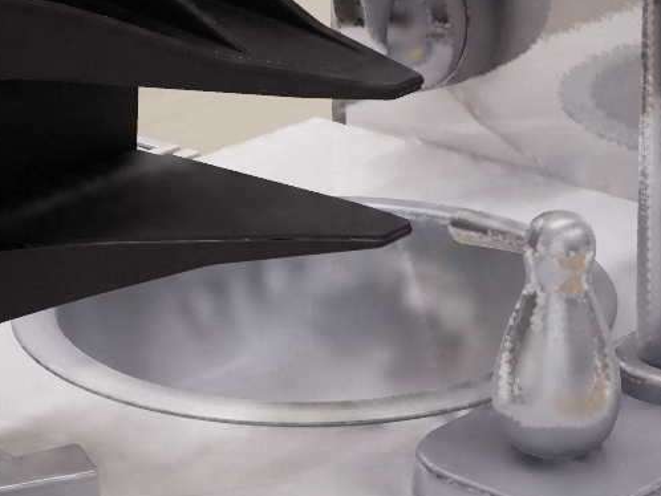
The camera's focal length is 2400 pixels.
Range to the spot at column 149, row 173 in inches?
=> approx. 21.4 inches
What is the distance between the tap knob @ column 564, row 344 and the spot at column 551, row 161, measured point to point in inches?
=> approx. 8.8 inches
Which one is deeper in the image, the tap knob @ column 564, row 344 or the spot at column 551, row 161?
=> the spot at column 551, row 161
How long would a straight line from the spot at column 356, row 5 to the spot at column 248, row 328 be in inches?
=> approx. 3.9 inches
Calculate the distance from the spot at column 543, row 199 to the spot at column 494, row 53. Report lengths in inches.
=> approx. 2.0 inches
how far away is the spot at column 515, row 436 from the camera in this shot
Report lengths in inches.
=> approx. 20.5 inches
